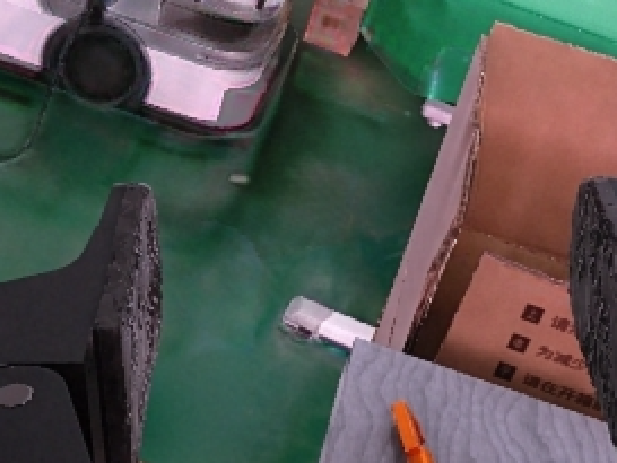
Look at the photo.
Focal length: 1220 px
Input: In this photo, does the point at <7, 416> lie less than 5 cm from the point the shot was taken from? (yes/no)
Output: No.
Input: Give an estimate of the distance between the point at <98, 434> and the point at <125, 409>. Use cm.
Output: About 0.4 cm.
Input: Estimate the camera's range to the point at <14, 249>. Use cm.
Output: About 189.9 cm.
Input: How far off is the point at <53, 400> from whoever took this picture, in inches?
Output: About 4.5 in.
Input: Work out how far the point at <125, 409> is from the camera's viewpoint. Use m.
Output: About 0.131 m.
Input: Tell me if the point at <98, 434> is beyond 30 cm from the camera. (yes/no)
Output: No.
